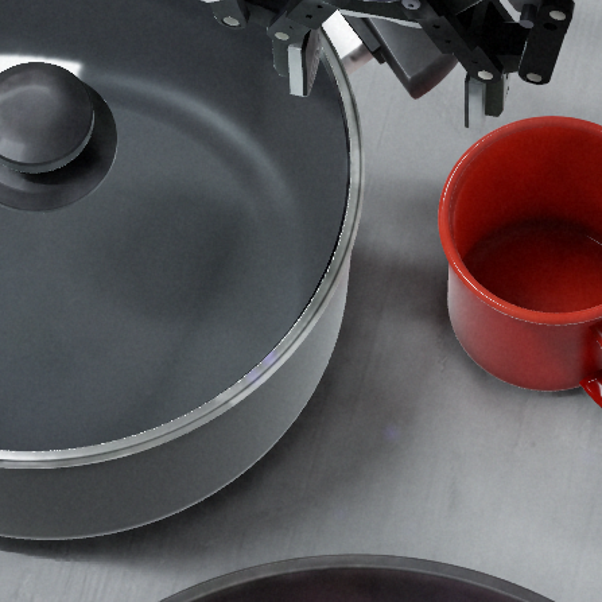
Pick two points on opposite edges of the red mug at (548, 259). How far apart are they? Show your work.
True size ~ 11.2 cm
Edges: (531, 390), (568, 117)
Apparent size = sqrt((568 - 531)**2 + (390 - 117)**2) = 275 px
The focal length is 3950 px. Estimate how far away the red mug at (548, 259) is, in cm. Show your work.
Distance from the camera = focal length * true size / apparent size = 3950 * 11.2 / 275 = 160.9 cm
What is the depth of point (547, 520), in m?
1.575
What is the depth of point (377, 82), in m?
1.666
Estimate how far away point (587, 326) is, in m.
1.544
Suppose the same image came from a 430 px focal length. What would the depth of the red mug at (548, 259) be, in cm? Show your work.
Distance from the camera = focal length * true size / apparent size = 430 * 11.2 / 275 = 17.5 cm
